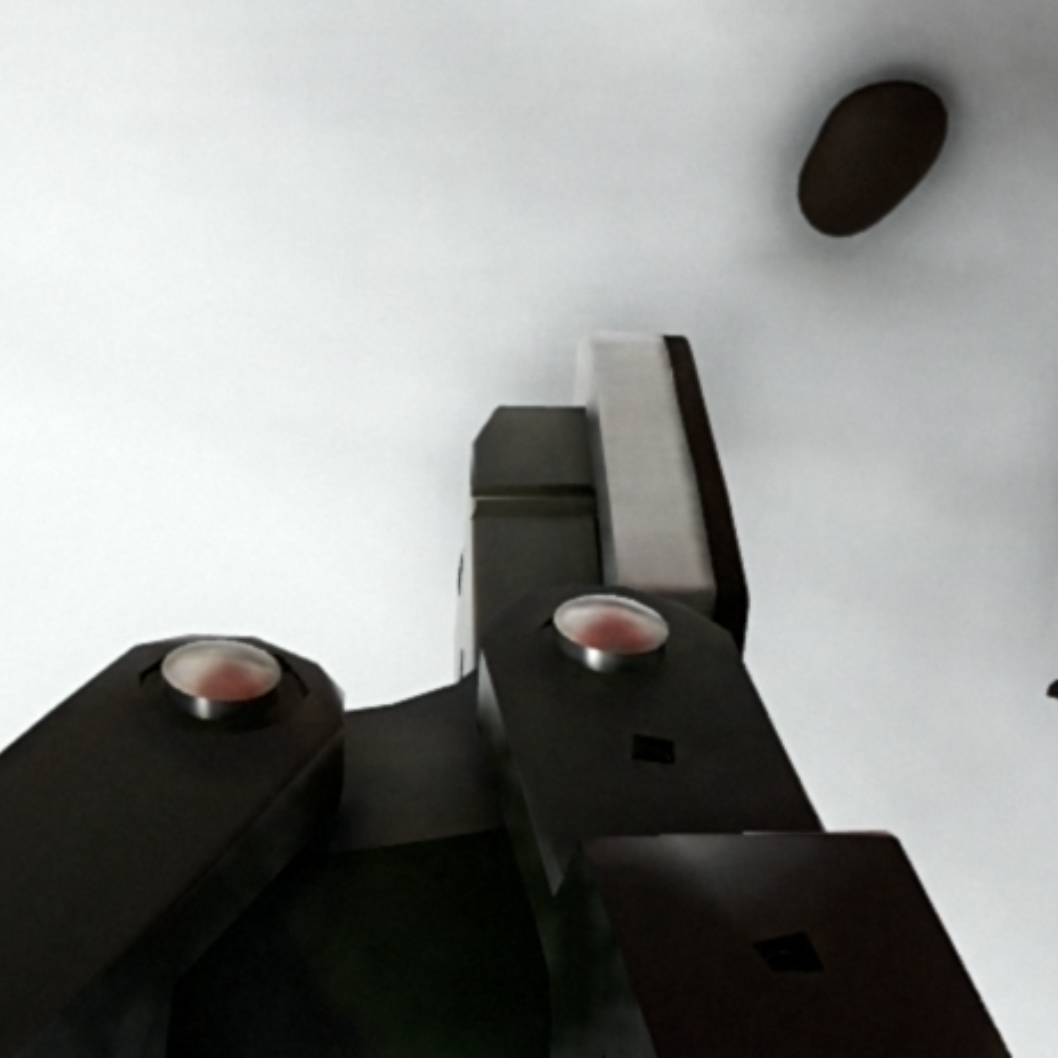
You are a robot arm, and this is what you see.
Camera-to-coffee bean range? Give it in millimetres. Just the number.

175

